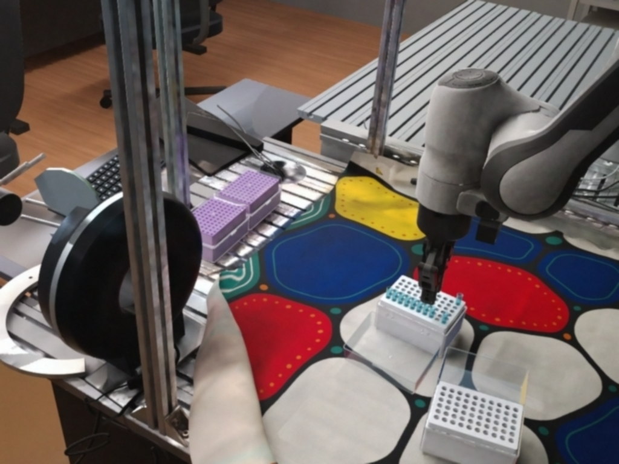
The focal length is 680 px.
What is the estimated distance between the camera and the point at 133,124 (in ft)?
2.140

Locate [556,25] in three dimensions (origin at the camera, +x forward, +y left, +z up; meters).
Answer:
(2.232, -0.805, 0.673)

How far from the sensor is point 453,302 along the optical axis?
1072 millimetres

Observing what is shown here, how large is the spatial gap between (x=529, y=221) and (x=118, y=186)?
84.2 centimetres

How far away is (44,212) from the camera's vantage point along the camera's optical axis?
133.8cm

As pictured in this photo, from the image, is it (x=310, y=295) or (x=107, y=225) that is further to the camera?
(x=310, y=295)

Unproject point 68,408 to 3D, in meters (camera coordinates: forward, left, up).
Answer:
(1.169, 0.412, -0.301)

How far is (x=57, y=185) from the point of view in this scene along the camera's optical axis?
941mm

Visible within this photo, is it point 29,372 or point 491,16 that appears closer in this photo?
point 29,372

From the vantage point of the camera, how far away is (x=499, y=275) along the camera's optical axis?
4.034 ft

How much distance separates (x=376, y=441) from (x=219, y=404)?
0.216 meters

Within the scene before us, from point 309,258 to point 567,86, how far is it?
0.984 meters

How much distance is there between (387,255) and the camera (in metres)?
1.260

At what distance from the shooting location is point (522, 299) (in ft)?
3.862

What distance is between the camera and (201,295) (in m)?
1.157

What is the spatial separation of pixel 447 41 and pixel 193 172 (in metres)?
0.968

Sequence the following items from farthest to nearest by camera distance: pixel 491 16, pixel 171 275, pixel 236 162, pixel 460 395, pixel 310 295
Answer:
pixel 491 16, pixel 236 162, pixel 310 295, pixel 171 275, pixel 460 395
